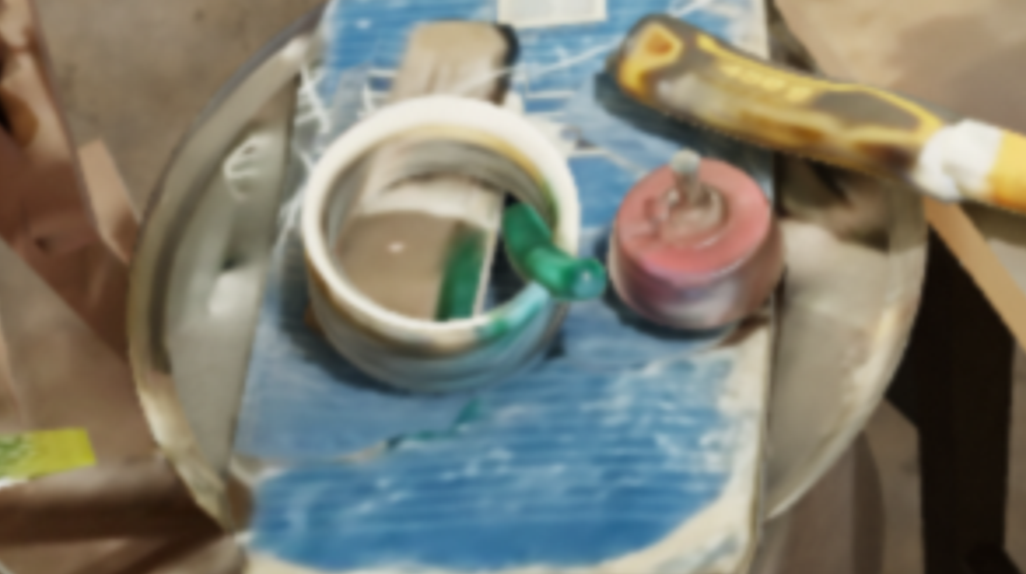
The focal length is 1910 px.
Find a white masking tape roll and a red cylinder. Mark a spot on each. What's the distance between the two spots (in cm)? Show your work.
White masking tape roll: at (432, 141), depth: about 71.6 cm
Red cylinder: at (726, 267), depth: about 66.5 cm
Difference across the image: about 11.1 cm
Depth difference = 71.6 - 66.5 = 5.1 cm
Straight-line distance = sqrt(difference across the image^2 + depth difference^2) = sqrt(11.1^2 + 5.1^2) = 12.2 cm
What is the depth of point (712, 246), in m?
0.672
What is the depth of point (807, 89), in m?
0.690
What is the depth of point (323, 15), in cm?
81.2
